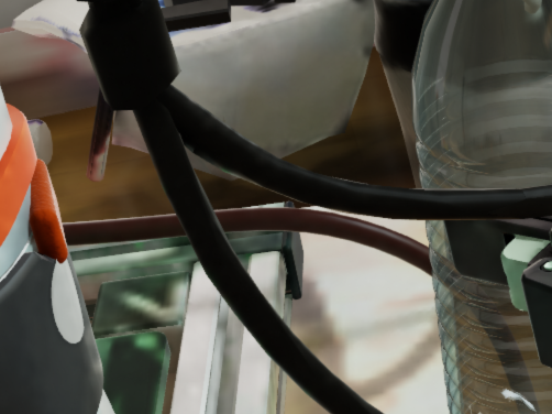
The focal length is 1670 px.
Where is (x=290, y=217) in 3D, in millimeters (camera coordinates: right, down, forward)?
(6, 4, 649)

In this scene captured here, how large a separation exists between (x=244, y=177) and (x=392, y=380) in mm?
425

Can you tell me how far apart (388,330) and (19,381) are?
29.5cm

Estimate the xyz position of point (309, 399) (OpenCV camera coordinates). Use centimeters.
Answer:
(1.3, 7.5, 64.5)

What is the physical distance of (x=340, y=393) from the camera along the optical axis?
238mm

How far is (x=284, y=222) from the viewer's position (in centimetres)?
65.0

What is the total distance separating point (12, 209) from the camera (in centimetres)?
39.4

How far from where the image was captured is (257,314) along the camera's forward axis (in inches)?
9.09

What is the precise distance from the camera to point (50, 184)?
0.428m

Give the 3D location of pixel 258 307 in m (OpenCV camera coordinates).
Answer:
(-0.002, 0.014, 0.230)

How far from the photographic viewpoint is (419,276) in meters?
0.703

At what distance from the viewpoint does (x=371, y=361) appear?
65.9cm

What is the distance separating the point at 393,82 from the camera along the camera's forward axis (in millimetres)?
1879

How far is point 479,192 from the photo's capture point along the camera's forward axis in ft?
0.808
